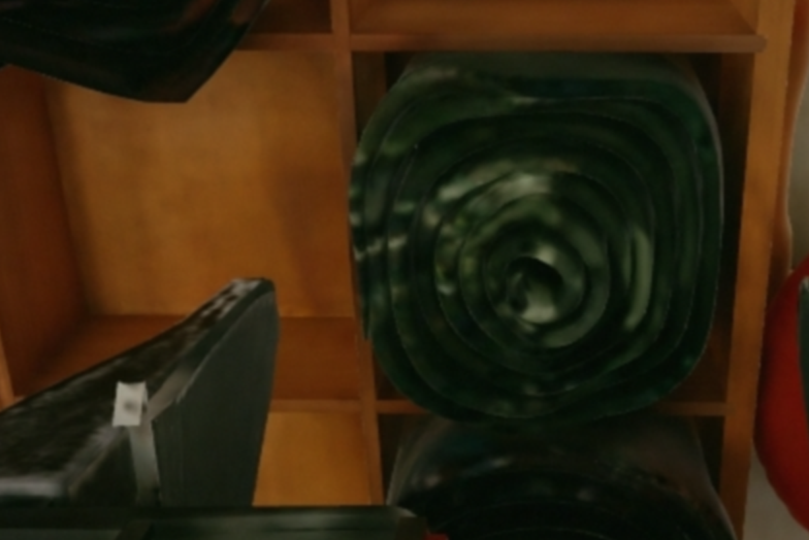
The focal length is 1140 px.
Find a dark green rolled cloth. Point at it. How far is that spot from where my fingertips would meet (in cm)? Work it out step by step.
Where the fingertips would meet: pixel (535, 358), depth ~ 19.9 cm
Dark green rolled cloth: pixel (602, 300), depth ~ 22.7 cm
Ahead = object depth - fingertip depth = 22.7 - 19.9 = 2.8 cm
Right of the fingertips ~ 1.3 cm
Down from the fingertips ~ -1.0 cm
Distance = sqrt(ahead**2 + right**2 + down**2) = sqrt(2.8**2 + 1.3**2 + (-1.0)**2) = 3.2 cm
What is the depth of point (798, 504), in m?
0.270
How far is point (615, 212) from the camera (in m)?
0.232
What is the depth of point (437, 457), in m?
0.248
